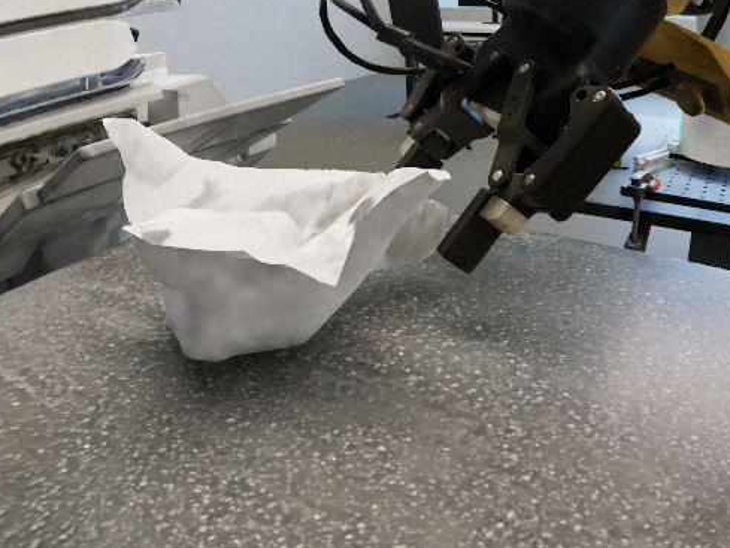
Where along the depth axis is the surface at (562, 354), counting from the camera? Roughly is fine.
The range from the camera to the surface at (562, 354) is 12 in.
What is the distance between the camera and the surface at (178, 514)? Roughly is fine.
The depth at the surface at (178, 514) is 8 in.
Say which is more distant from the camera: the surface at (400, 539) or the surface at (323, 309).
Checking the surface at (400, 539) against the surface at (323, 309), the farther from the camera turns out to be the surface at (323, 309).
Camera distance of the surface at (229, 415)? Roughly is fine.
The surface at (229, 415) lies at roughly 10 in from the camera.
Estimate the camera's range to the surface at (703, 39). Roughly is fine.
The distance between the lens and the surface at (703, 39) is 12 in.
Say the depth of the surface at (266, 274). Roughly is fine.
The depth of the surface at (266, 274) is 10 in.
